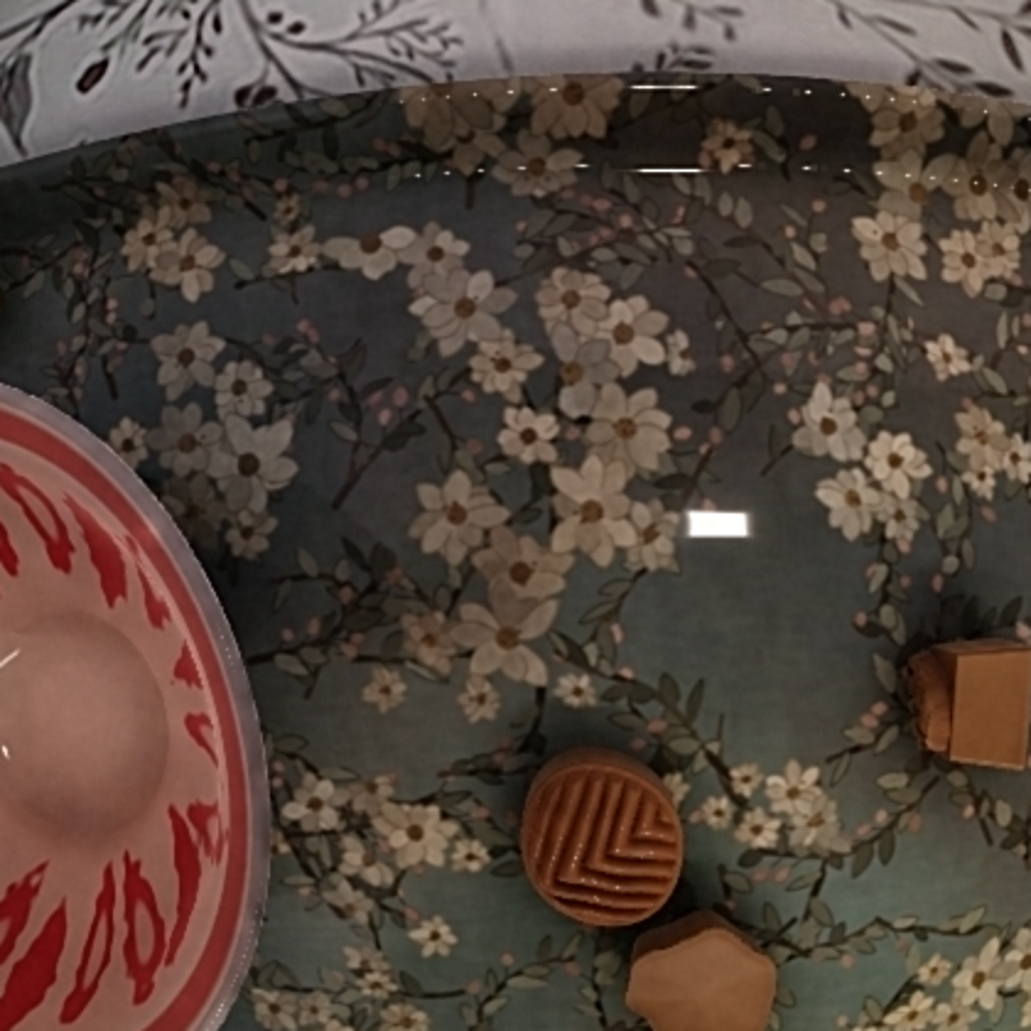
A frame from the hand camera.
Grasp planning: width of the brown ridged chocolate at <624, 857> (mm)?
28 mm.
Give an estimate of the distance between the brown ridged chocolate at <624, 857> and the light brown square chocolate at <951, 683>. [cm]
6.4 cm.
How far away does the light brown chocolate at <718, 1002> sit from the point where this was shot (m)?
0.141 m.
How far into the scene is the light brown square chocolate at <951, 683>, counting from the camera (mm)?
129 mm.
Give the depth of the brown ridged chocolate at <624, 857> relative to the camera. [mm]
140 mm.
